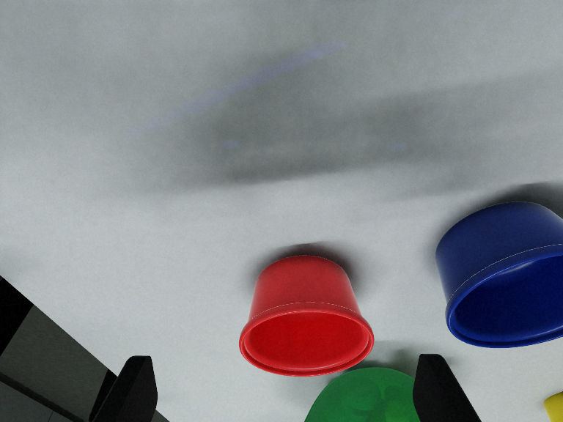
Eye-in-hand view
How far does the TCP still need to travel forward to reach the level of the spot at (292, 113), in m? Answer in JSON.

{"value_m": 0.041}

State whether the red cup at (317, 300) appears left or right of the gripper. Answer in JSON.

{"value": "right"}

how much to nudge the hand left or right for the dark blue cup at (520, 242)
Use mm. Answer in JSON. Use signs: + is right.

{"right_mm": 100}

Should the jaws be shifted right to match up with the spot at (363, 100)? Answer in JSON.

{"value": true}

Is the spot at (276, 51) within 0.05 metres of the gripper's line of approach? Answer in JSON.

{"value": false}

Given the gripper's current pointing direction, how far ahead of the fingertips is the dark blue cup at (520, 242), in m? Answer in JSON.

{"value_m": 0.030}

